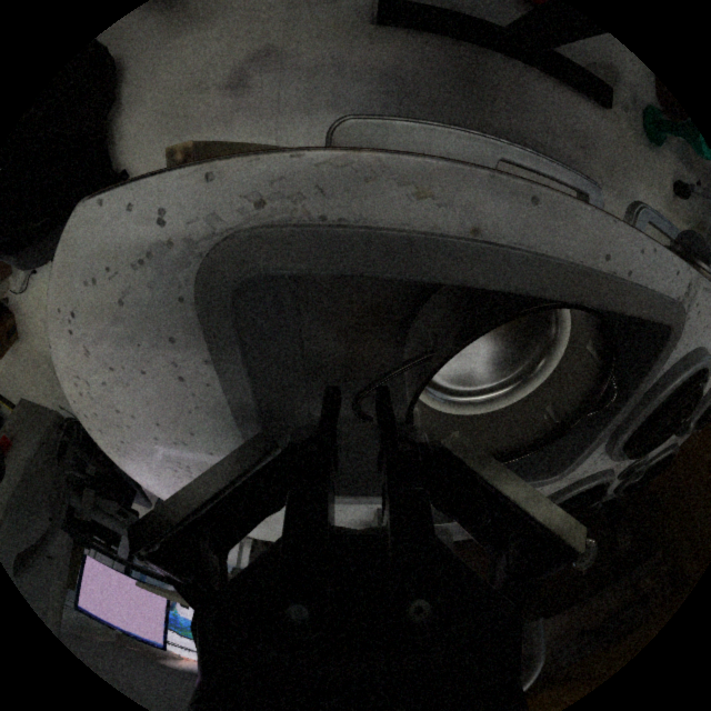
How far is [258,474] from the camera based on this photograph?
8.2 centimetres

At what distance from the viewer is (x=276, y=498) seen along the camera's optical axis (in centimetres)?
9.1

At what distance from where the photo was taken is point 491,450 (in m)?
0.177

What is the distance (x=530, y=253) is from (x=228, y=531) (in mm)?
133

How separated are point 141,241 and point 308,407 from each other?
171 millimetres

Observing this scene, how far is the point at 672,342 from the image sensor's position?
0.298ft

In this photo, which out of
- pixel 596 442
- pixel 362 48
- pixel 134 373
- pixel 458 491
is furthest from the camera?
pixel 362 48

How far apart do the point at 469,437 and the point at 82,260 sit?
243 millimetres

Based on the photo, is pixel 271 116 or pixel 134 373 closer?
pixel 134 373

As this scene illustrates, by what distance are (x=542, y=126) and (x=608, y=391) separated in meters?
0.663

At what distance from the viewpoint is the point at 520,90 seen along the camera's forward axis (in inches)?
13.78

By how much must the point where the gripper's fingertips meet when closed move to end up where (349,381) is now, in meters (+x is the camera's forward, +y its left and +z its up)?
(0.063, 0.005, 0.003)

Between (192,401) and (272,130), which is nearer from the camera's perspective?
(192,401)

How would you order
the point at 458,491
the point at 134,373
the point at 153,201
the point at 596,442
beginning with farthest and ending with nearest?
the point at 596,442, the point at 134,373, the point at 458,491, the point at 153,201

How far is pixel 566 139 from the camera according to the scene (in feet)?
1.324

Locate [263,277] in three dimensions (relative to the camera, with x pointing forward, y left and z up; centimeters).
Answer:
(10.7, 3.7, 3.2)

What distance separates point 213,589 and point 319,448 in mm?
58

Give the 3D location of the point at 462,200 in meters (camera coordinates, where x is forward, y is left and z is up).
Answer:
(0.066, -0.029, 0.043)

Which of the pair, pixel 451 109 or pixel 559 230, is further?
pixel 451 109

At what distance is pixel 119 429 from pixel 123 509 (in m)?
1.336

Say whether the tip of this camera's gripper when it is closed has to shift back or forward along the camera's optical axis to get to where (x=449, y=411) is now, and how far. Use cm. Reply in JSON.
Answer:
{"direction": "forward", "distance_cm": 6.3}

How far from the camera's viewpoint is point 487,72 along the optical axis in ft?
1.107

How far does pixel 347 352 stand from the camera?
0.606ft

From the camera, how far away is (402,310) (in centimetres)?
16.4

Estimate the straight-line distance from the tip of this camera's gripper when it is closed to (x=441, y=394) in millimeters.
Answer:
92

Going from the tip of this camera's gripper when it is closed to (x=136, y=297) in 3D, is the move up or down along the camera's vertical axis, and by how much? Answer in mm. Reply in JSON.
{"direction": "up", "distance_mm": 44}

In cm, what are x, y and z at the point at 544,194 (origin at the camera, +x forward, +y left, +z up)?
(6.2, -5.6, 4.8)
